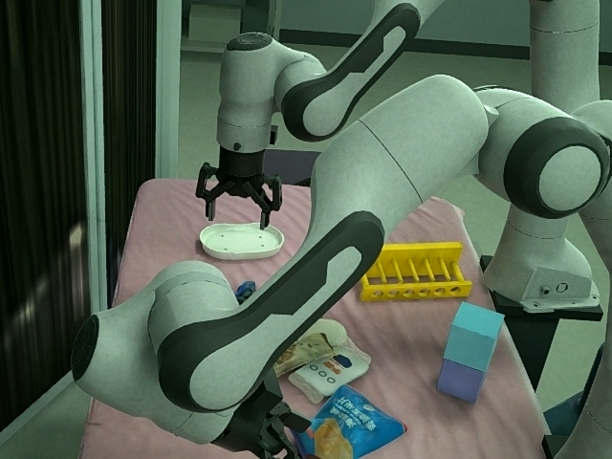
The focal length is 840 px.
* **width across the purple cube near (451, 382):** 0.2 ft
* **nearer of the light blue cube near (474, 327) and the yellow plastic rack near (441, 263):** The light blue cube
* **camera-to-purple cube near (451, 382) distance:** 4.5 ft
